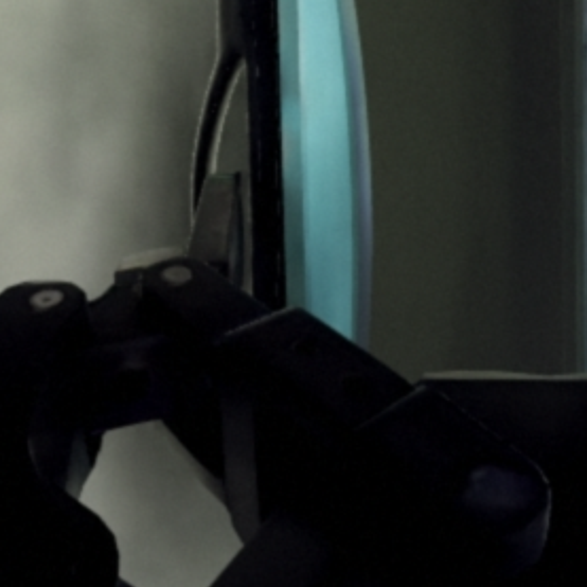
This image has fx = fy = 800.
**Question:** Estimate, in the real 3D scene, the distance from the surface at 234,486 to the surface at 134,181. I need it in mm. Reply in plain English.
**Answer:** 95 mm or so.

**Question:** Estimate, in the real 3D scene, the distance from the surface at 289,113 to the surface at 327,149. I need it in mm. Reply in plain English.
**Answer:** 11 mm or so.

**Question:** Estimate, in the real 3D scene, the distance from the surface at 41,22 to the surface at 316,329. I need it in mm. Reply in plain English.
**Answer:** 105 mm or so.

